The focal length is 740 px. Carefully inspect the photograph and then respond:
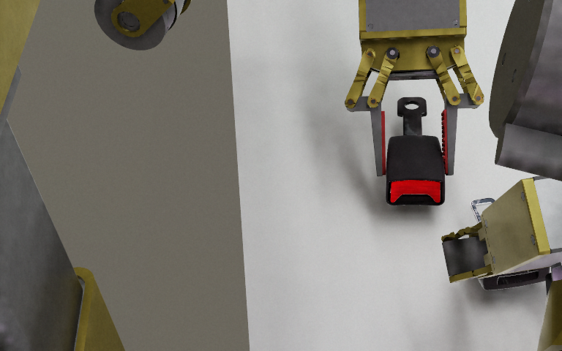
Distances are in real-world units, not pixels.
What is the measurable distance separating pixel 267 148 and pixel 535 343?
327 mm

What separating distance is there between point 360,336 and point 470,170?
0.217 meters

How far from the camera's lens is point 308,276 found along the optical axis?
0.620 m

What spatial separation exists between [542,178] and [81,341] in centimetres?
32.5

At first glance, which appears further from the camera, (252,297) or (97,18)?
(97,18)

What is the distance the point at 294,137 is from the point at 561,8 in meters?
0.557

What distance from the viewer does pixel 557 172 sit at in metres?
0.222

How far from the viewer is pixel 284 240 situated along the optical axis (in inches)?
25.76

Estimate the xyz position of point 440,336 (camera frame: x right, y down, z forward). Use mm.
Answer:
(121, 122, 560)

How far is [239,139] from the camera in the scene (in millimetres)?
771

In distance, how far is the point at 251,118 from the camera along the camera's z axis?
2.610ft

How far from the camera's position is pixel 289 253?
0.642 metres

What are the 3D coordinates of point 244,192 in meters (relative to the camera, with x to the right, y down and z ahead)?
(-0.035, 0.016, 0.707)

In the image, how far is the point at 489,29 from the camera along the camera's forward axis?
87.6 centimetres

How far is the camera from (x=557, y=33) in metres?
0.209

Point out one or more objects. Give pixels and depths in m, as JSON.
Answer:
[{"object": "black seat belt buckle", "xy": [407, 167], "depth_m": 0.631}]

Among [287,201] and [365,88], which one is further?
[365,88]

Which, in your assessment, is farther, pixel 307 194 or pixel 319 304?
pixel 307 194
